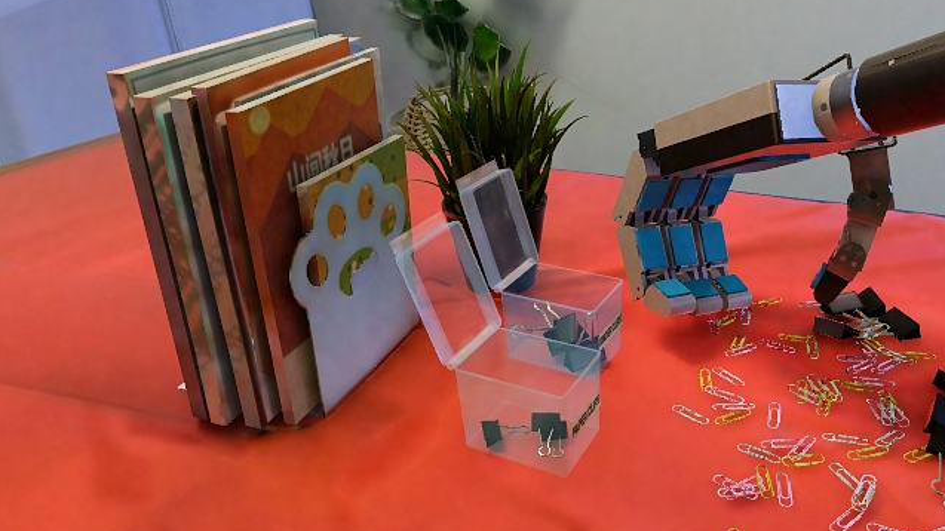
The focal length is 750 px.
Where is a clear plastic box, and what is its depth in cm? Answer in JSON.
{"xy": [519, 383], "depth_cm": 49.8}
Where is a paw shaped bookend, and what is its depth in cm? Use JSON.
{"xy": [371, 304], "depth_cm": 53.6}
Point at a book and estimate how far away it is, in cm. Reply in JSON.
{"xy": [143, 77], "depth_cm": 41.4}
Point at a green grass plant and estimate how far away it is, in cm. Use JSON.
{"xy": [468, 138], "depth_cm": 60.8}
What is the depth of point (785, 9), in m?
2.200
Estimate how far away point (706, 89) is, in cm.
240.7
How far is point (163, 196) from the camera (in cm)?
42.7
